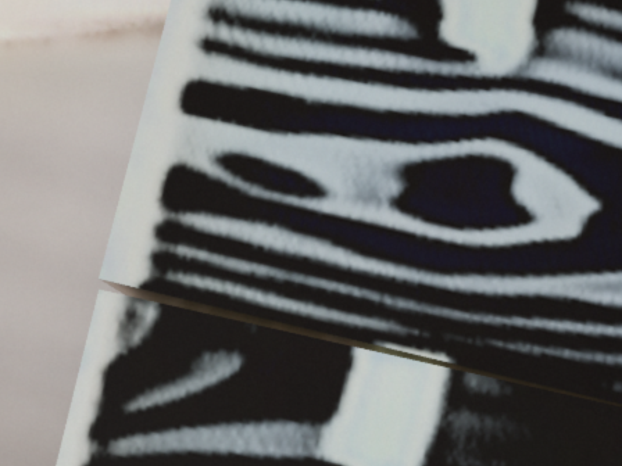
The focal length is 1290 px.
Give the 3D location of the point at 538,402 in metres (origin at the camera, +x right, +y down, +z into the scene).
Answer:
(0.070, 0.053, 0.394)

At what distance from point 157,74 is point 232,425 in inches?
4.64

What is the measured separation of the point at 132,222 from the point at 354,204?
7.2 cm

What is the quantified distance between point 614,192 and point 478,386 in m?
0.075

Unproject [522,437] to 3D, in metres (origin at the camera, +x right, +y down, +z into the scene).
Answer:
(0.065, 0.063, 0.392)

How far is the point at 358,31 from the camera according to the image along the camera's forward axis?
42.2cm

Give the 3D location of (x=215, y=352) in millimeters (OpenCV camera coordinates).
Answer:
(-30, 38, 407)

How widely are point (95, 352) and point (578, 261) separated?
0.511 feet

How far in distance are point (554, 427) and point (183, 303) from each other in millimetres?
127

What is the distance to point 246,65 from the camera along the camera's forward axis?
424 mm

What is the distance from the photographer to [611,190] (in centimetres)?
40.3

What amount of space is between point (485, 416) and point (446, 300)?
38 mm

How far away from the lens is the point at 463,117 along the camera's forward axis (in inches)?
16.26

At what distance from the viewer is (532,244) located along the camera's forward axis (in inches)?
15.86

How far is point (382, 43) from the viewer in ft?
1.380

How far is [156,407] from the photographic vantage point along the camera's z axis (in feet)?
1.333

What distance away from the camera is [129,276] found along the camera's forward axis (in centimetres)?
41.5

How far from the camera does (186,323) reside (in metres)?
0.410
